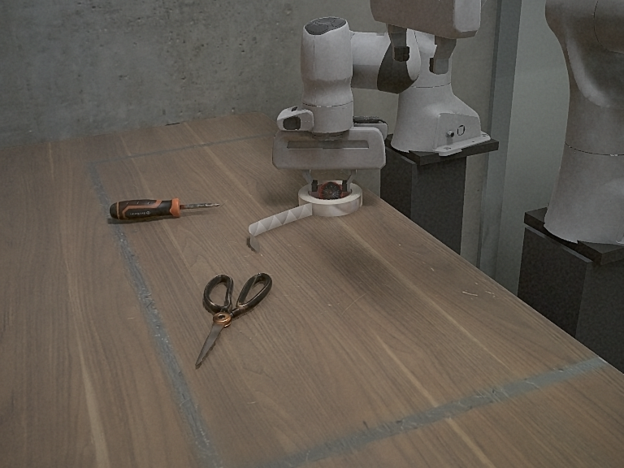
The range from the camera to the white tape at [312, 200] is 1.163 meters.
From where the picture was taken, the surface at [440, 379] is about 0.739 meters away.
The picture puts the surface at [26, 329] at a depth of 0.866 meters.
